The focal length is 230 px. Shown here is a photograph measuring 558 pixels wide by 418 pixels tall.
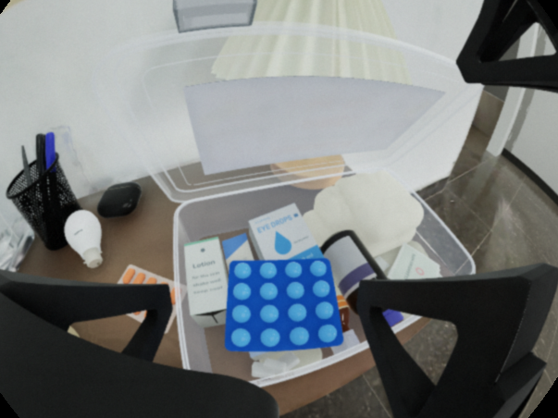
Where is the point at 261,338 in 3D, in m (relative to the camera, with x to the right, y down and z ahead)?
(-0.010, 0.078, 0.124)

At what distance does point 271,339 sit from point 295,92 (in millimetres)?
138

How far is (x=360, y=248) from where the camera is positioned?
0.554ft

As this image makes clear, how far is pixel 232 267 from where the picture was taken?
0.521 feet

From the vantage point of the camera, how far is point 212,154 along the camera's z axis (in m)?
0.141

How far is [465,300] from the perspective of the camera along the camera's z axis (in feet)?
0.114

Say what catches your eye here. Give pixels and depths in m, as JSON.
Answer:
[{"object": "white light bulb", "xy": [88, 239], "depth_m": 0.173}, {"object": "black mesh pen holder", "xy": [60, 244], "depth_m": 0.187}, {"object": "blue pill strip", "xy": [296, 313], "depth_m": 0.134}, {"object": "black earbud case", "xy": [129, 196], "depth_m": 0.233}]

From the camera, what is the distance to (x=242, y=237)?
0.186m

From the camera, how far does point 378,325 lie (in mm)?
75

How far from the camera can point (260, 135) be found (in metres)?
0.135

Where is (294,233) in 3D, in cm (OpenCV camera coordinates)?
(1.2, 1.9, 17.9)

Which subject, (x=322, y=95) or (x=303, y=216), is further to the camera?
(x=303, y=216)

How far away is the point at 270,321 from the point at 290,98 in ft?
0.424

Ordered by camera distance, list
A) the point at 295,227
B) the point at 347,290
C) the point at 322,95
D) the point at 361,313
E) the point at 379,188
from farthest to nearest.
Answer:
the point at 379,188, the point at 295,227, the point at 347,290, the point at 322,95, the point at 361,313

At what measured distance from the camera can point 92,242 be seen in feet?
0.576

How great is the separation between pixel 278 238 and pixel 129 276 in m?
0.144

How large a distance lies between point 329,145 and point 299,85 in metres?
0.080

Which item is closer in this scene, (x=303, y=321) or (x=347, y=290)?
(x=303, y=321)
